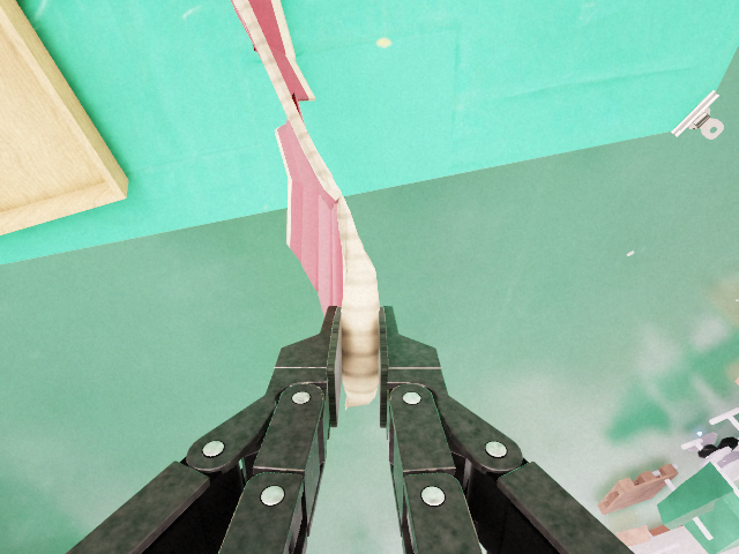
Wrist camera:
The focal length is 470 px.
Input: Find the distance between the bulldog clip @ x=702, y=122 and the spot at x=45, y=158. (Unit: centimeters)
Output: Looks like 91.9 cm.
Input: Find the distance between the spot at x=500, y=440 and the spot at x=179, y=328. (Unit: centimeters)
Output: Looks like 175.0 cm.
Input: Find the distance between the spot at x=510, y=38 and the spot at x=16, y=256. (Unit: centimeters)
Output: Looks like 67.0 cm.
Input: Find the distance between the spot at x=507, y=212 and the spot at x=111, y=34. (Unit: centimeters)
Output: Looks like 151.8 cm.
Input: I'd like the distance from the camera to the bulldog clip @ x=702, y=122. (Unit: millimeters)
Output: Maybe 746 mm.
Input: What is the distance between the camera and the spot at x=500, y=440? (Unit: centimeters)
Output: 9.9 cm or so.
